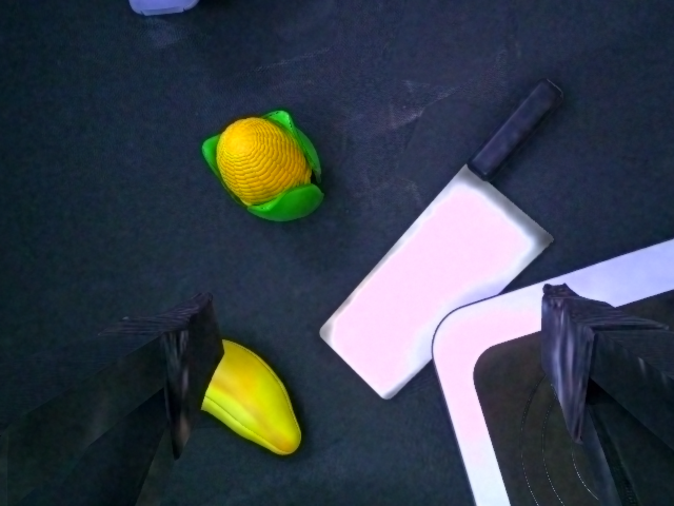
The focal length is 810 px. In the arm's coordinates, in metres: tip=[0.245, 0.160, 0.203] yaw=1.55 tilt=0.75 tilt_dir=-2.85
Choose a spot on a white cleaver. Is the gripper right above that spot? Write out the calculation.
White cleaver: pixel (464, 261)
Spot straight below the gripper: (515, 355)
Gap right in the picture: about -0.027 m
Gap up in the picture: about 0.046 m
Picture right, in the arm's axes = (cos(yaw), sin(yaw)) = (cos(1.55), sin(1.55)) = (0.021, 1.000)
Picture up, in the arm's axes = (-sin(yaw), cos(yaw)) = (-1.000, 0.021)
Move = gap right * picture right + gap up * picture up = -0.027 * (0.021, 1.000) + 0.046 * (-1.000, 0.021) = (-0.047, -0.026) m
Target = tip + move = (0.245, 0.160) + (-0.047, -0.026) = (0.198, 0.134) m
Distance to move = sqrt((-0.047)^2 + (-0.026)^2) = 0.054 m
Lined up (within 0.02 m)? 0.054 >= 0.02, so no
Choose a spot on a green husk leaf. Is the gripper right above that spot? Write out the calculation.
Green husk leaf: pixel (279, 115)
Spot straight below the gripper: (515, 355)
Gap right in the picture: about -0.102 m
Gap up in the picture: about 0.109 m
Picture right, in the arm's axes = (cos(yaw), sin(yaw)) = (cos(1.55), sin(1.55)) = (0.021, 1.000)
Picture up, in the arm's axes = (-sin(yaw), cos(yaw)) = (-1.000, 0.021)
Move = gap right * picture right + gap up * picture up = -0.102 * (0.021, 1.000) + 0.109 * (-1.000, 0.021) = (-0.111, -0.100) m
Target = tip + move = (0.245, 0.160) + (-0.111, -0.100) = (0.134, 0.060) m
Distance to move = sqrt((-0.111)^2 + (-0.100)^2) = 0.149 m
Lined up (within 0.02 m)? 0.149 >= 0.02, so no
